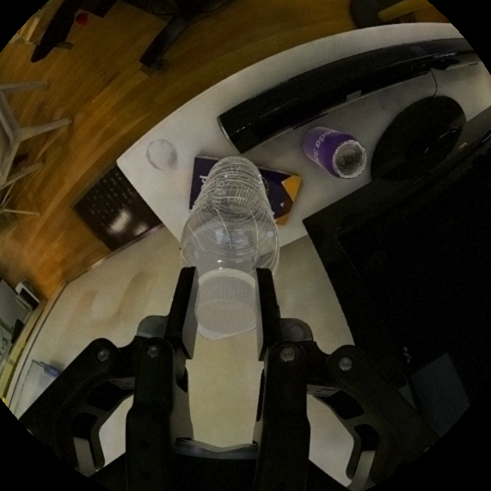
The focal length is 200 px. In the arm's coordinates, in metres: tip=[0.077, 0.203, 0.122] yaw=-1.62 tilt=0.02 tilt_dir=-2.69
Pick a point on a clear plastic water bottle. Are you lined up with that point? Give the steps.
Clear plastic water bottle: at (214, 245)
Where the gripper would land: (232, 173)
Gap right in the image: about -0.005 m
Gap up in the image: about 0.016 m, ignoring height (the point only appears below the landing spot because of the viewpoint)
Image right, in the arm's axes = (cos(yaw), sin(yaw)) = (cos(-1.62), sin(-1.62)) = (-0.049, -0.999)
Image up, in the arm's axes = (-sin(yaw), cos(yaw)) = (0.999, -0.049)
Move = gap right * image right + gap up * image up = -0.005 * (-0.049, -0.999) + 0.016 * (0.999, -0.049) = (0.016, 0.004) m
New position = tip + move = (0.077, 0.203) + (0.016, 0.004) = (0.093, 0.207) m
Length of the move = sqrt(0.016^2 + 0.004^2) = 0.016 m
Lined up (within 0.02 m)? 0.016 < 0.02, so yes
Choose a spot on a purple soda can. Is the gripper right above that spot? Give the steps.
Purple soda can: at (334, 156)
Where the gripper would land: (232, 173)
Gap right in the image: about 0.129 m
Gap up in the image: about 0.028 m
Image right, in the arm's axes = (cos(yaw), sin(yaw)) = (cos(-1.62), sin(-1.62)) = (-0.049, -0.999)
Image up, in the arm's axes = (-sin(yaw), cos(yaw)) = (0.999, -0.049)
Move = gap right * image right + gap up * image up = 0.129 * (-0.049, -0.999) + 0.028 * (0.999, -0.049) = (0.022, -0.130) m
New position = tip + move = (0.077, 0.203) + (0.022, -0.130) = (0.099, 0.073) m
Length of the move = sqrt(0.022^2 + (-0.130)^2) = 0.132 m
Lined up (within 0.02 m)? 0.132 >= 0.02, so no
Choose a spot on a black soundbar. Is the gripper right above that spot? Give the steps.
Black soundbar: at (314, 103)
Where the gripper would land: (232, 173)
Gap right in the image: about 0.112 m
Gap up in the image: about 0.094 m
Image right, in the arm's axes = (cos(yaw), sin(yaw)) = (cos(-1.62), sin(-1.62)) = (-0.049, -0.999)
Image up, in the arm's axes = (-sin(yaw), cos(yaw)) = (0.999, -0.049)
Move = gap right * image right + gap up * image up = 0.112 * (-0.049, -0.999) + 0.094 * (0.999, -0.049) = (0.088, -0.116) m
New position = tip + move = (0.077, 0.203) + (0.088, -0.116) = (0.165, 0.087) m
Length of the move = sqrt(0.088^2 + (-0.116)^2) = 0.146 m
Lined up (within 0.02 m)? 0.146 >= 0.02, so no
